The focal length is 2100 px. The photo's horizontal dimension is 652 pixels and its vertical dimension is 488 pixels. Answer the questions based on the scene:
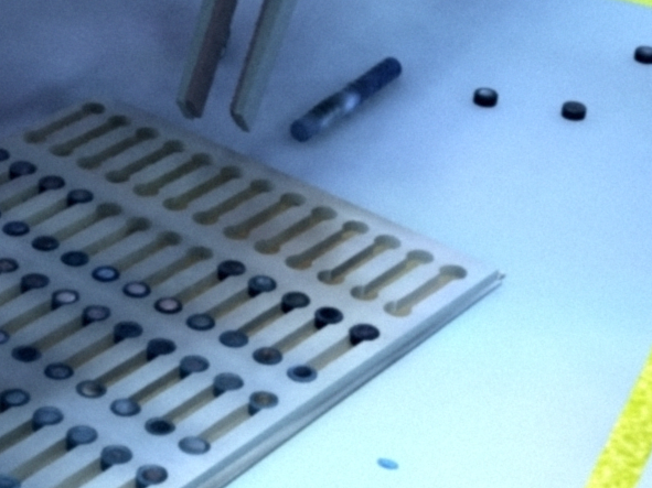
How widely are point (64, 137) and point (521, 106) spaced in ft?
0.695

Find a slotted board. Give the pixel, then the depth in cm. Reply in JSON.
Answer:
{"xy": [106, 449], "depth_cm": 69.9}

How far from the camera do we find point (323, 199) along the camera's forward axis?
2.803ft

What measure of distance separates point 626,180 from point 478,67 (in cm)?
11.4

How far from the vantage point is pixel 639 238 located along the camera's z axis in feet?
2.826

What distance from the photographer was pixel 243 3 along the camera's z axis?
1.025m

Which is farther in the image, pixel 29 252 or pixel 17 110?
pixel 17 110

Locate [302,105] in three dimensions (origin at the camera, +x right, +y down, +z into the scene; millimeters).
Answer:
(-10, -62, 939)

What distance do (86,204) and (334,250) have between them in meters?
0.102

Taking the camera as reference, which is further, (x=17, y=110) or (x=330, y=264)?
(x=17, y=110)

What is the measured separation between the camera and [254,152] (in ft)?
2.944

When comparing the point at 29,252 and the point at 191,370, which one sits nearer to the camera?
the point at 191,370

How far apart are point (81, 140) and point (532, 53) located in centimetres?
23.7

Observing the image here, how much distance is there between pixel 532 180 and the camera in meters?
0.896

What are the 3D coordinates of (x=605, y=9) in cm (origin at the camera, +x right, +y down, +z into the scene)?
(13.9, -11.7, 105.3)

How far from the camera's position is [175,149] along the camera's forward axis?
2.920 ft

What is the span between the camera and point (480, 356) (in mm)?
778

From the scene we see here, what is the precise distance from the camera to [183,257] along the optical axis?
809mm
